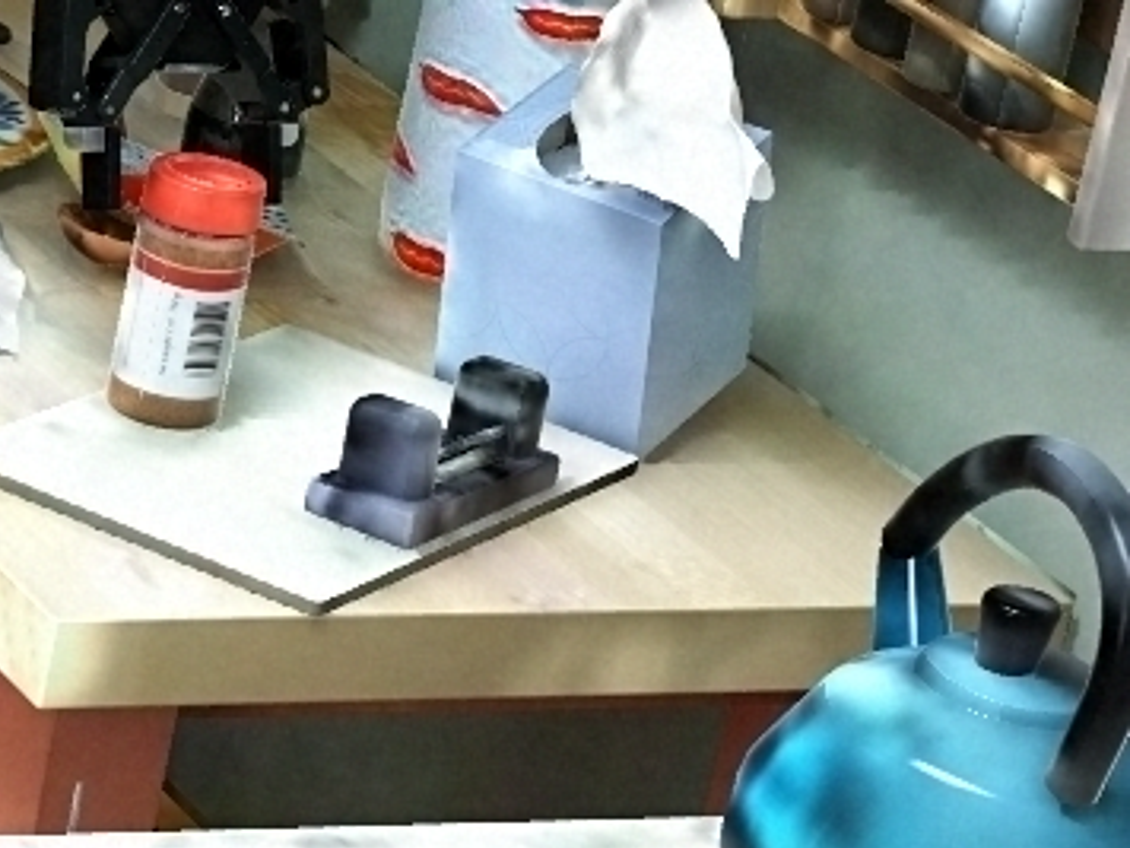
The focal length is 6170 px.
The true width of the red capped spice jar at pixel 150,347 is 0.05 m.
In real life, the red capped spice jar at pixel 150,347 is about 0.09 m long.
The picture puts the red capped spice jar at pixel 150,347 at a depth of 2.78 m.
